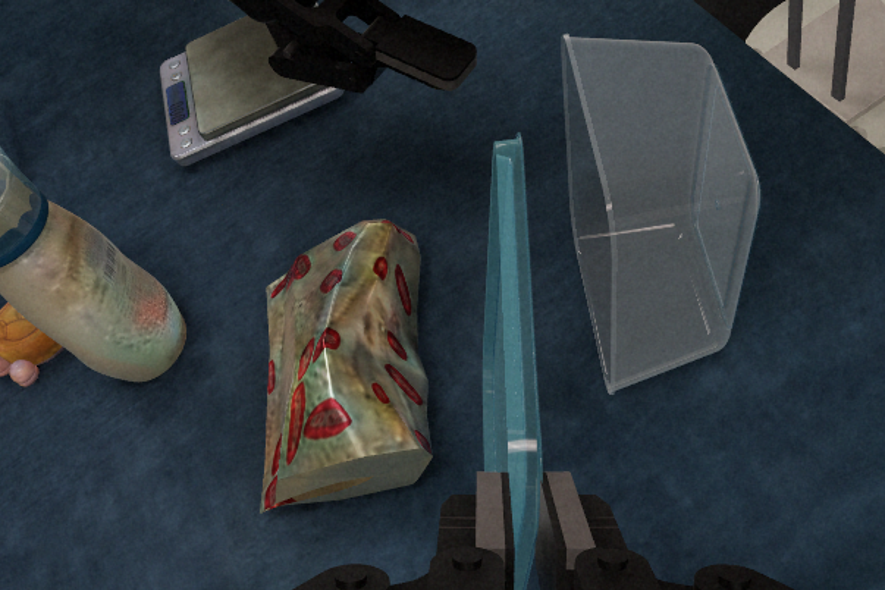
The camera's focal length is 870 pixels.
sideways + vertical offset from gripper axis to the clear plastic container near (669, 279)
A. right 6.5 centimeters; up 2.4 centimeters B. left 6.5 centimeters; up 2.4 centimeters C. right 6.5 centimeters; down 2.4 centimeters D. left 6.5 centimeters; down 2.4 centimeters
A
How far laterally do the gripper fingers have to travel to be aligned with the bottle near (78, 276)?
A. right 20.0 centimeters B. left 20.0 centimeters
B
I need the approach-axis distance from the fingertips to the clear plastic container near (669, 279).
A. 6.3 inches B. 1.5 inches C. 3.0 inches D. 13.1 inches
A
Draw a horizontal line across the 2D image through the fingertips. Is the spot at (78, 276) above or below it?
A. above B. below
A
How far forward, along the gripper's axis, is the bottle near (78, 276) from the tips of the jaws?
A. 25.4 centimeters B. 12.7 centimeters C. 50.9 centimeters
A
